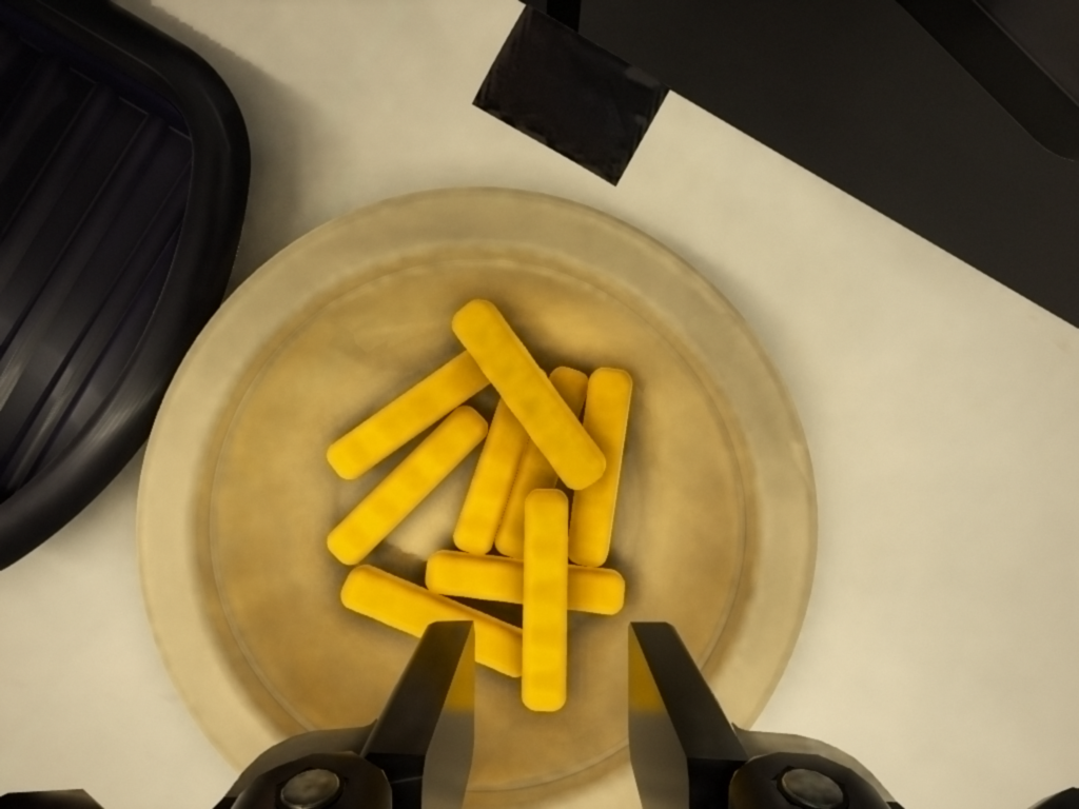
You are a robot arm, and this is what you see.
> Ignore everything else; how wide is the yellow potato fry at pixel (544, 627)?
1.1 cm.
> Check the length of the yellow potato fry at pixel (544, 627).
5.5 cm.
